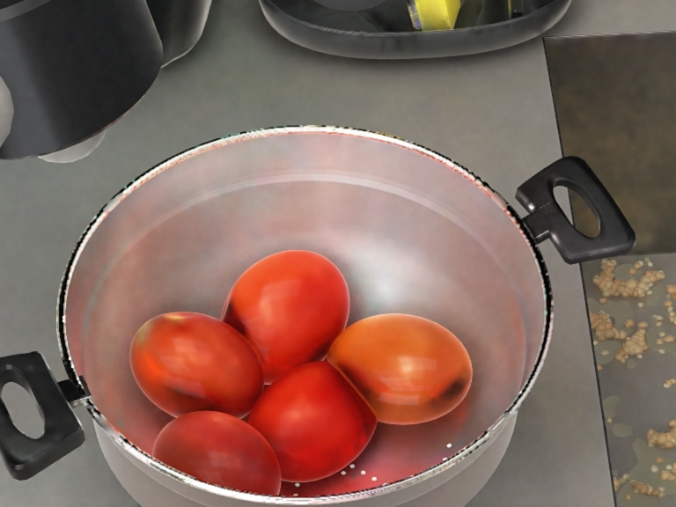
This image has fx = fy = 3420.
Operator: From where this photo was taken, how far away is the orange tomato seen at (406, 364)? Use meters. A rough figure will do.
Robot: 1.7
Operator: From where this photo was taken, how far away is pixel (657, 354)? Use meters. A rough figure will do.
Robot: 2.1
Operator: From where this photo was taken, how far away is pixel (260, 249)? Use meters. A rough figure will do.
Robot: 1.8
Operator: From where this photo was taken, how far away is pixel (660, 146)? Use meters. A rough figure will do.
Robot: 2.1
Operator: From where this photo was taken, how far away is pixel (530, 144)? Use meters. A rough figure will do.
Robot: 1.9
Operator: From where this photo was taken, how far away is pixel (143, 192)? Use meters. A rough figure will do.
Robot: 1.7
